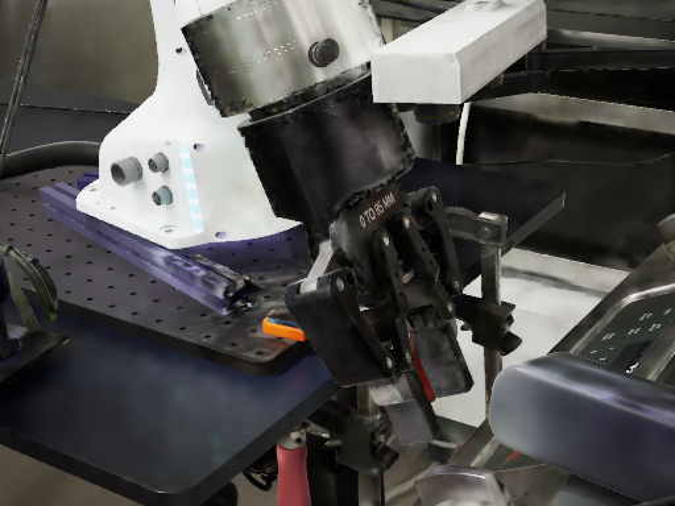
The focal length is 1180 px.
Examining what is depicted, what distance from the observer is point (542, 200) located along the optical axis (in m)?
1.17

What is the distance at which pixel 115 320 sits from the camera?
0.95 metres

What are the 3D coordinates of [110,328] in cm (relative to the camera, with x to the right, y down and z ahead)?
(-18.6, 6.2, 96.4)

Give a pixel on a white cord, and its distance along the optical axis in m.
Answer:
(466,108), 1.792 m

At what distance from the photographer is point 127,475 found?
0.78 metres

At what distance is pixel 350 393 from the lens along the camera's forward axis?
107.3 centimetres

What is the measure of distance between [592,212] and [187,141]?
1087 millimetres

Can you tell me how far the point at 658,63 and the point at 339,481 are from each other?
1.993ft

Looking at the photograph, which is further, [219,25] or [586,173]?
[586,173]

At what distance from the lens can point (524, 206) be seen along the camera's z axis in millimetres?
1155

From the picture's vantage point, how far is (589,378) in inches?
15.61

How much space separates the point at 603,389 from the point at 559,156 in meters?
1.56

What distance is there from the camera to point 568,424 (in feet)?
1.28

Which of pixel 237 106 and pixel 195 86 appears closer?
pixel 237 106

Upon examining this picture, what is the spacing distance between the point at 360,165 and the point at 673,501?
0.767ft

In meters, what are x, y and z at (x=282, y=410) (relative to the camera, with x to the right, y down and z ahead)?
(-0.039, 0.112, 0.843)

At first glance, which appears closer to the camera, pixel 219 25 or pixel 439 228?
pixel 219 25

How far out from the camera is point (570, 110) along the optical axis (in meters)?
1.87
